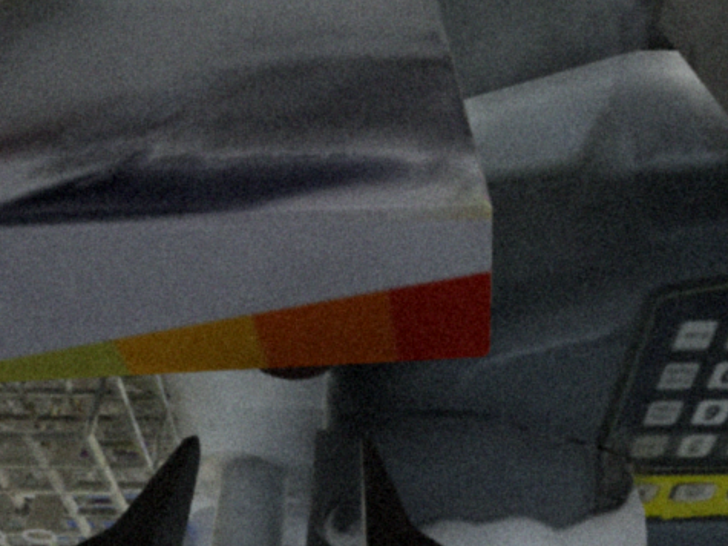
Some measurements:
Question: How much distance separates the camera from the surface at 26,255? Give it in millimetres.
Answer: 104mm

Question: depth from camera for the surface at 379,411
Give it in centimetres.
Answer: 18.6cm

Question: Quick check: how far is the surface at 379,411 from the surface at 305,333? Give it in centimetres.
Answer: 7.7cm

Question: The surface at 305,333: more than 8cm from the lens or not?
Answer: yes

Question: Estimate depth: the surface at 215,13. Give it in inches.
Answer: 5.5in

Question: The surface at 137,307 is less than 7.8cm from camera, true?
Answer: no

